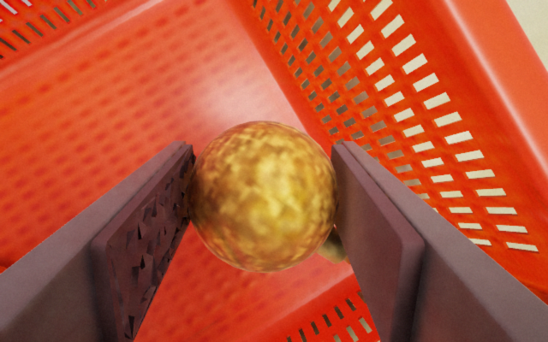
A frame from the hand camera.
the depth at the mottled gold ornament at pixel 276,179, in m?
0.071

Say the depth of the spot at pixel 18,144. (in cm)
18.3

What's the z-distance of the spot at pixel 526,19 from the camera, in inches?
8.1

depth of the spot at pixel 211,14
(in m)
0.190

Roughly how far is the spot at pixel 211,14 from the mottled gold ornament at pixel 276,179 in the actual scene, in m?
0.152

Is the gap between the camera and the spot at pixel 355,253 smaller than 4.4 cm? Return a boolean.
false

